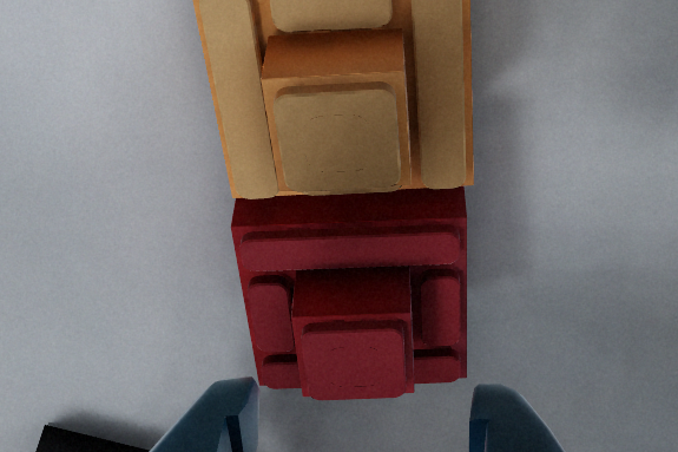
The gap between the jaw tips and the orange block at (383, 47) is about 0.04 m.
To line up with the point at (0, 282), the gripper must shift left.
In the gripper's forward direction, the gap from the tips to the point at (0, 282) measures 0.04 m.
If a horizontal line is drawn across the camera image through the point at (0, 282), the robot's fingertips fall below it.
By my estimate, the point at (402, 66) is 0.12 m from the camera.
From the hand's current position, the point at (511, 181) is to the right.
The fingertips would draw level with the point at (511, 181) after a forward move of 0.04 m.
